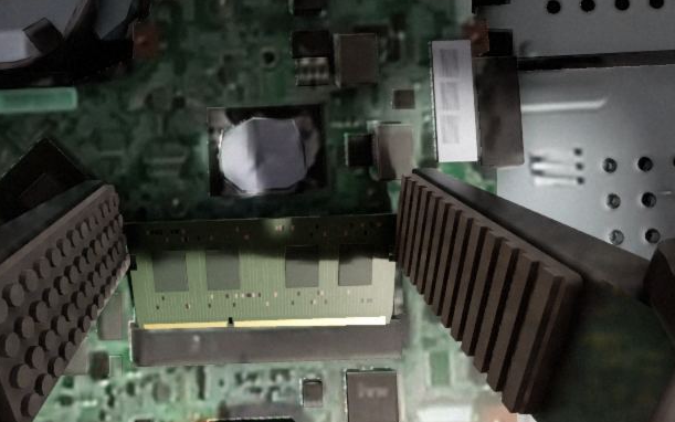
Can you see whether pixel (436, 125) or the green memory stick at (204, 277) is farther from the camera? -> Pixel (436, 125) is deeper.
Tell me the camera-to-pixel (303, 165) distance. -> 112 mm from the camera.
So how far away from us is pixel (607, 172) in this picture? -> The depth is 135 mm.
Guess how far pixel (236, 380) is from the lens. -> Depth: 100 mm.
